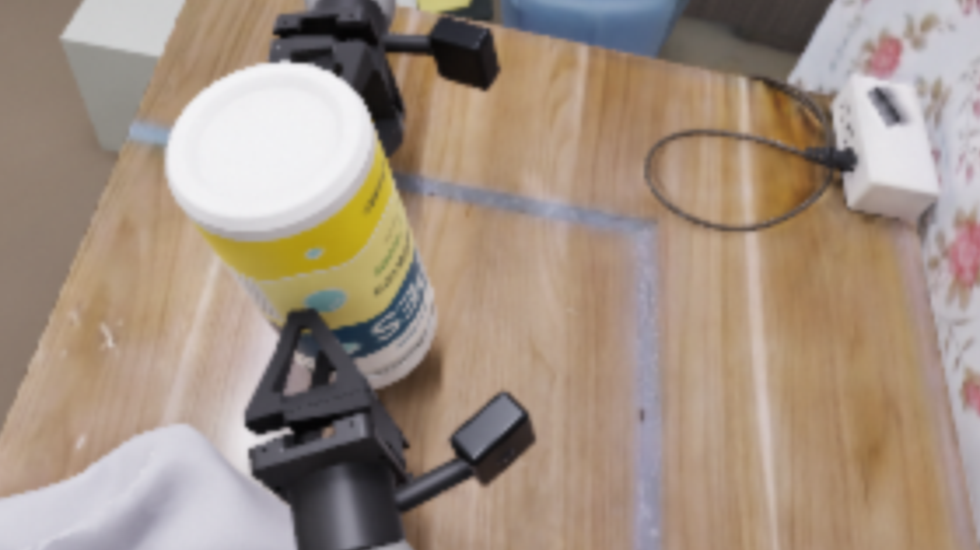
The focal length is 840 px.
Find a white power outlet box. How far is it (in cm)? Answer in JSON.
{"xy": [873, 127], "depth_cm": 80.2}
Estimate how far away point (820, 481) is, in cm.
66.1
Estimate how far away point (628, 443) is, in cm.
64.8
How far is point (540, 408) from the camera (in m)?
0.649
